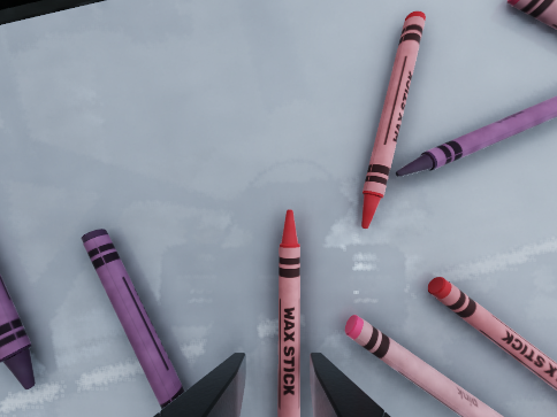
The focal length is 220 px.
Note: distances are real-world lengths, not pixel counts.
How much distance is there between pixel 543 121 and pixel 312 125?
0.302 feet

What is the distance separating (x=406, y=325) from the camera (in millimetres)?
90

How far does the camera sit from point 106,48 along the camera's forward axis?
9.9 centimetres

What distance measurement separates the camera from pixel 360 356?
9.0 centimetres

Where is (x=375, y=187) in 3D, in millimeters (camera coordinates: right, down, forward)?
(38, -9, 84)

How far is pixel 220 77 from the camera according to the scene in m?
0.096

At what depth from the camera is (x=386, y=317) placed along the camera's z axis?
0.297 feet

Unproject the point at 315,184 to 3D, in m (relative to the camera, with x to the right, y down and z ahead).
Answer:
(0.016, -0.011, 0.093)

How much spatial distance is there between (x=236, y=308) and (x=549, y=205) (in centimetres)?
13.5

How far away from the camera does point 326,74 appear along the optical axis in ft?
0.309

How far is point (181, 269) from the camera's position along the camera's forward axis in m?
0.095

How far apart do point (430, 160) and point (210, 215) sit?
0.091 meters

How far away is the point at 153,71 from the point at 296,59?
63 mm

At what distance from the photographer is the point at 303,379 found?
9.1cm
